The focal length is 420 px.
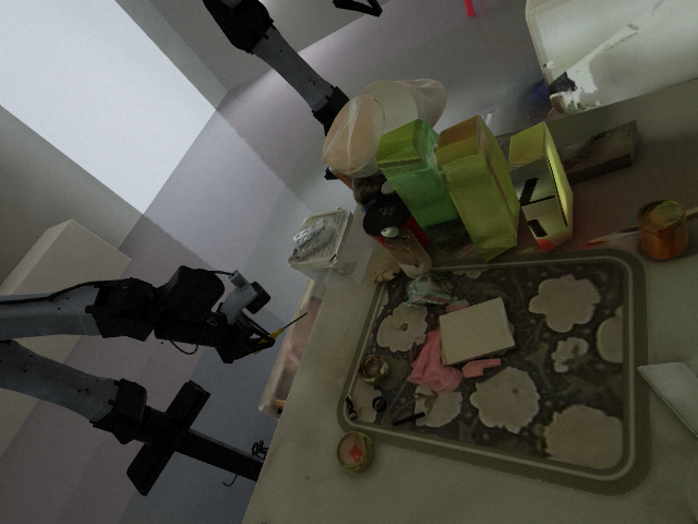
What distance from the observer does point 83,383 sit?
71.5 centimetres

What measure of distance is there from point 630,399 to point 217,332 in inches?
22.23

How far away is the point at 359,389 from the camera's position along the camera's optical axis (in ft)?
2.16

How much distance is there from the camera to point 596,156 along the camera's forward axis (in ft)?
2.10

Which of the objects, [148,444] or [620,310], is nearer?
[620,310]

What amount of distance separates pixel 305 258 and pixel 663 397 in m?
0.55

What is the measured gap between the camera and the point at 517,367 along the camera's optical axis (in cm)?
54.2

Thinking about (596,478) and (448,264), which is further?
(448,264)

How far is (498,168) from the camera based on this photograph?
0.62m

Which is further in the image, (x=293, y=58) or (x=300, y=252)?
(x=293, y=58)

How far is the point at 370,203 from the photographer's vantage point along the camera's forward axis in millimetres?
803

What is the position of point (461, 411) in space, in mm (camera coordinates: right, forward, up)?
(146, 549, -192)

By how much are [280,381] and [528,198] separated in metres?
0.67

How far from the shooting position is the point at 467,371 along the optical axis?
1.877 ft

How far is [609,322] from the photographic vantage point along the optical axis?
512 millimetres

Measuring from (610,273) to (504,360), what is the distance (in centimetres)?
17.6

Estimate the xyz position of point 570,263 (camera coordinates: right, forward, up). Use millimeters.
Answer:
(306, 585, -2)
